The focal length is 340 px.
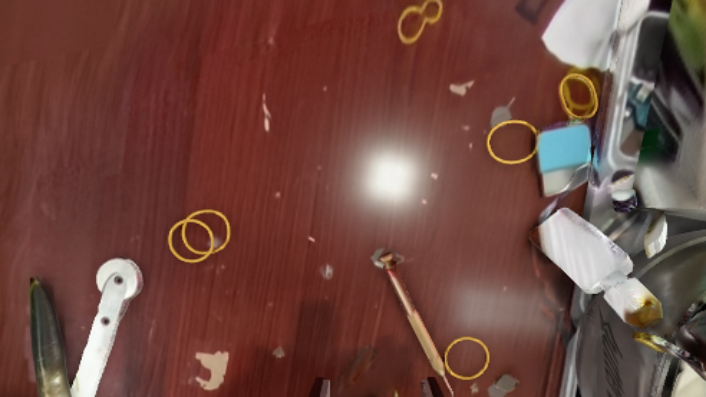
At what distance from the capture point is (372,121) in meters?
0.25

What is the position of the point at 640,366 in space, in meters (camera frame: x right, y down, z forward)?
(0.168, 0.098, 0.182)

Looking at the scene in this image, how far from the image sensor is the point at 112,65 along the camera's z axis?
24.8 centimetres

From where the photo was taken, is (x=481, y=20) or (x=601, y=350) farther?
(x=481, y=20)

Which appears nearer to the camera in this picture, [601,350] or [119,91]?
[601,350]

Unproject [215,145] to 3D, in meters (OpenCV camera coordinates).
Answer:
(-0.096, -0.037, 0.248)

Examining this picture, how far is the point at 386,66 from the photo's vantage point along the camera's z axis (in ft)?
0.82

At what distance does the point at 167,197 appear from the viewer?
247 mm

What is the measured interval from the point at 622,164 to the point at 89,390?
16.41 inches

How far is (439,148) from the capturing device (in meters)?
0.25

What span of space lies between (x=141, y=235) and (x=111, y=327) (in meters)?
0.07

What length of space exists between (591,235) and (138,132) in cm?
31.6

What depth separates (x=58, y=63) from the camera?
248 millimetres

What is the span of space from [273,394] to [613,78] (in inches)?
13.40

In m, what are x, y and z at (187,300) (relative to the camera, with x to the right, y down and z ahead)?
(-0.120, 0.075, 0.247)

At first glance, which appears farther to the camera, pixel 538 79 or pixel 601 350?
pixel 538 79

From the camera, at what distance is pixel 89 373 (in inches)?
9.55

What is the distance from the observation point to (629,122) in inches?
9.38

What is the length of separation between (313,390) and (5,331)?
0.25 meters

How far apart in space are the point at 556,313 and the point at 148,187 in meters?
0.32

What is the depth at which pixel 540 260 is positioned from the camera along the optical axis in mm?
249
